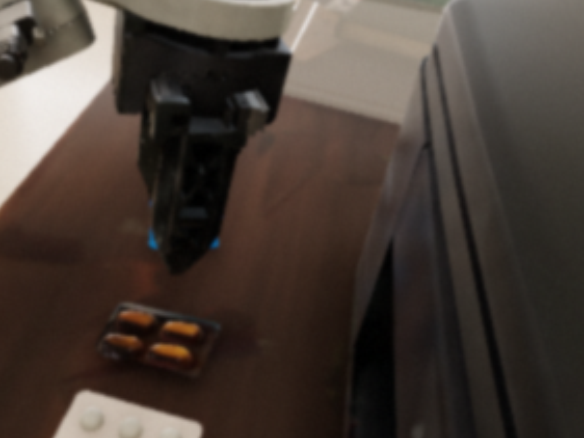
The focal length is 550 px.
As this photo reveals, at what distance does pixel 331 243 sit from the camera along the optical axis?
1.145ft

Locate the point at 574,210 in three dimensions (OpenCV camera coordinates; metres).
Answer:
(0.056, -0.001, 0.121)

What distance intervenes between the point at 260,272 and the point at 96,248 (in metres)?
0.098

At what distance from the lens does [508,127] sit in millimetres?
147

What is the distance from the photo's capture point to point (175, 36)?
187mm

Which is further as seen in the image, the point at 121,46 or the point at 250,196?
the point at 250,196

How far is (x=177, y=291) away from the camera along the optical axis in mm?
300

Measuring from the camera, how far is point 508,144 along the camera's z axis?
5.55 inches

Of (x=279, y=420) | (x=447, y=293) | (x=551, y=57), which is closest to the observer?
(x=447, y=293)

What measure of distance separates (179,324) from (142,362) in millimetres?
27

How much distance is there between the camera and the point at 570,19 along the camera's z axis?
0.214 metres

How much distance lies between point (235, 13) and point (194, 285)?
0.550ft

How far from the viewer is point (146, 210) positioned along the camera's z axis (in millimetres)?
347

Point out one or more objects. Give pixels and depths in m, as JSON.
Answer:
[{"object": "brown blister pack", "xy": [163, 345], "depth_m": 0.261}]

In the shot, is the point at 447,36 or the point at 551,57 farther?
the point at 447,36

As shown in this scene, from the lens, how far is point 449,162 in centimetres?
17.1

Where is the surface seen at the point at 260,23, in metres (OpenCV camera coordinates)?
(-0.011, -0.064, 0.185)

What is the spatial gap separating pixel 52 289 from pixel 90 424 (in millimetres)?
89
